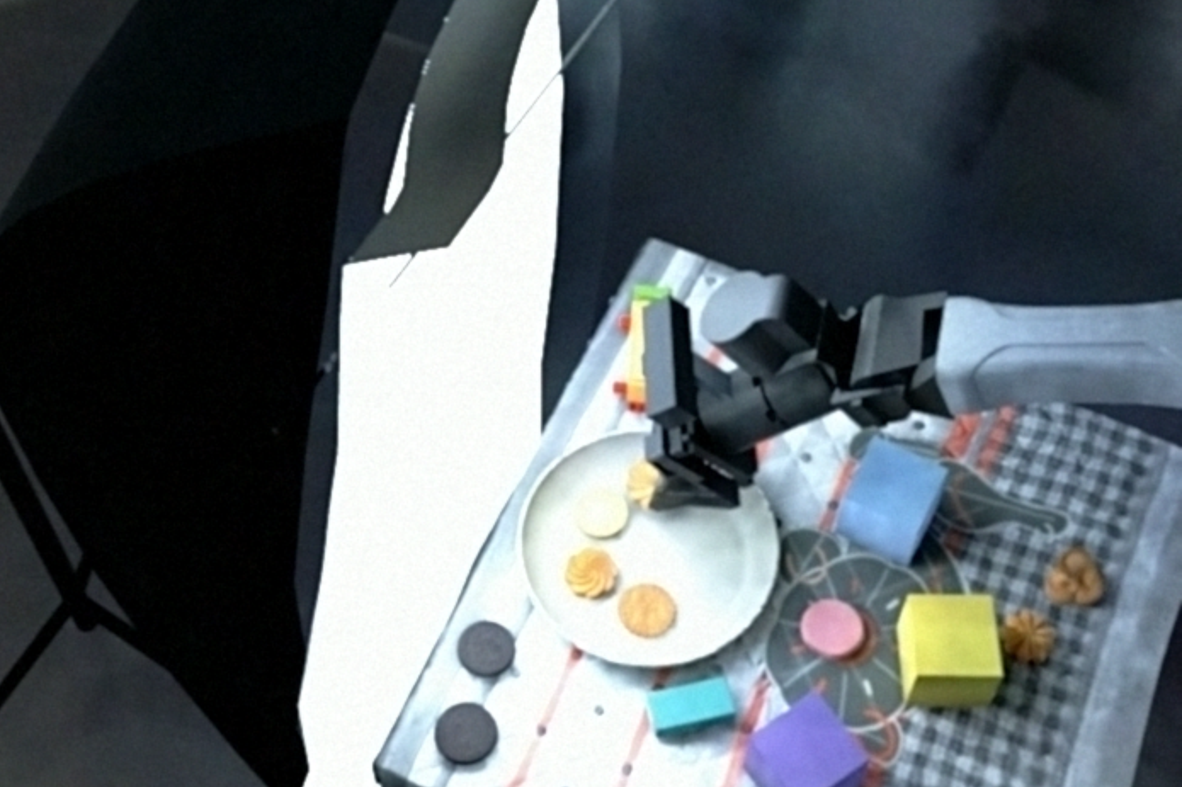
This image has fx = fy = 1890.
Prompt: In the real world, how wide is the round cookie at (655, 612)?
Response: Somewhere near 0.04m.

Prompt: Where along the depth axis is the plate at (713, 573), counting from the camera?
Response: I'd say 1.43m.

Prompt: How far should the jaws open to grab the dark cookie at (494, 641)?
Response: That'd be about 0.04m.

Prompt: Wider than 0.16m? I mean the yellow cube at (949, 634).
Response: No.

